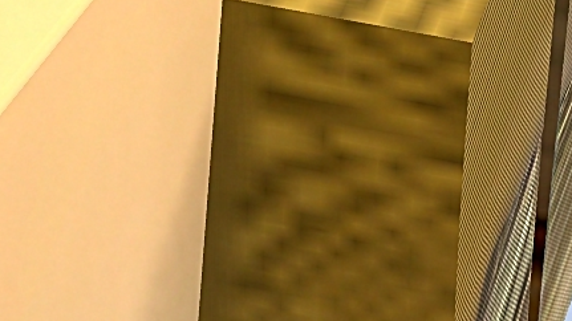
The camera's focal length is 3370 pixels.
Prompt: Is point x=238, y=19 nearer than 100 centimeters to the camera or not?
Response: yep

Prompt: Calculate the distance from point x=197, y=80 to point x=238, y=19. Tell me briefly.
Response: Roughly 3.7 centimeters.

Prompt: Estimate the distance between the camera and point x=333, y=319. Tell me briefly.
Response: Depth: 83.2 centimeters.

Prompt: Give the depth of point x=482, y=320 relative to the camera. Answer in a sentence.
Response: It's 90.0 centimeters away.

Prompt: Depth of point x=422, y=131 from the viewer? Tell me briefly.
Response: Somewhere near 80.2 centimeters.

Prompt: What's the distance to point x=197, y=80 from the camera position? Tell me briefly.
Response: Maybe 76.9 centimeters.

Prompt: is point x=485, y=73 further away than 100 centimeters from cam
Response: nope

Prompt: I'm checking: point x=215, y=264 further than 100 centimeters from the camera?
Response: nope

